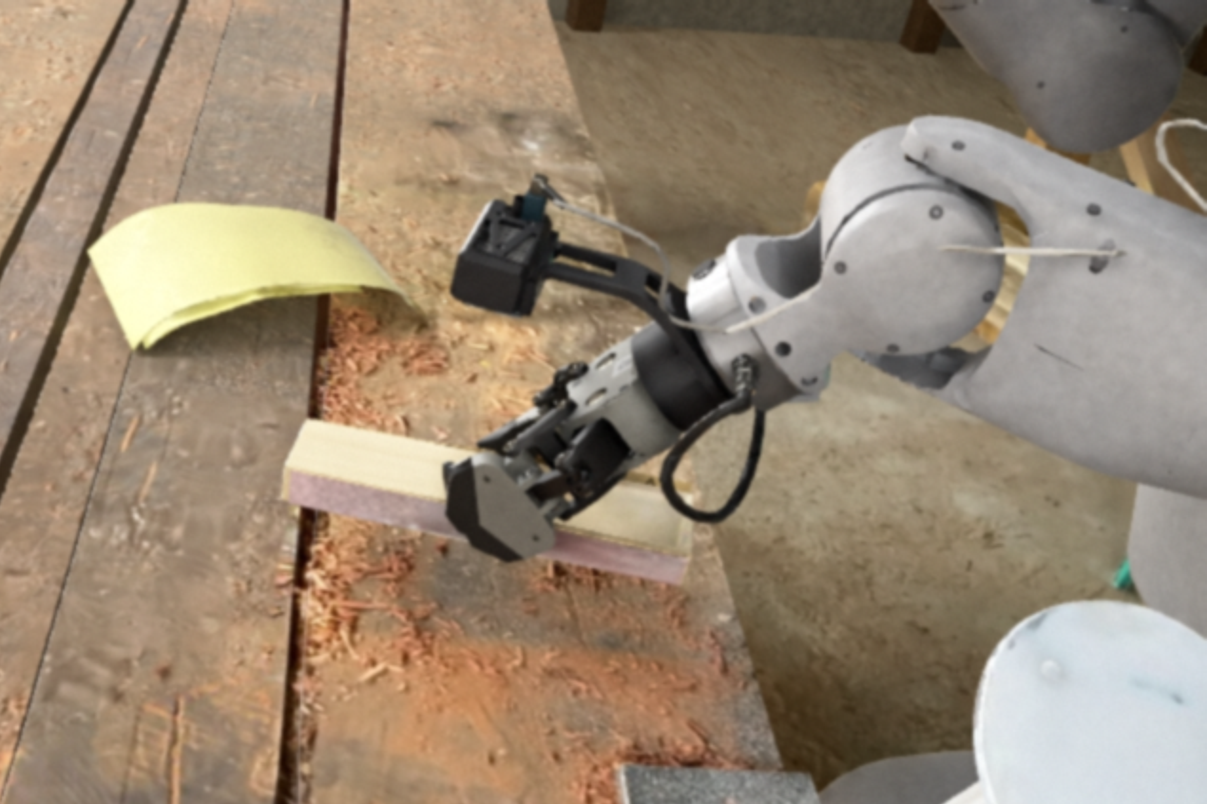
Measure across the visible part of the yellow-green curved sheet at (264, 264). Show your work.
True size ≈ 18.9 cm
Opposite edges: (103, 283), (368, 252)
Size in the image = √((368 - 103)² + (283 - 252)²) = 267 px
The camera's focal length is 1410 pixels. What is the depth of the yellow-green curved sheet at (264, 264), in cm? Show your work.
Distance = focal length × true size / size in the image = 1410 × 18.9 / 267 = 99.8 cm
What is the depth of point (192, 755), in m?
0.64
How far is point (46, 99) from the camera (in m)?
1.23
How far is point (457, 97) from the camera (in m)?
1.40
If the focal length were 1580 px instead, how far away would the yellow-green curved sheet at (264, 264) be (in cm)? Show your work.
Distance = focal length × true size / size in the image = 1580 × 18.9 / 267 = 111.8 cm
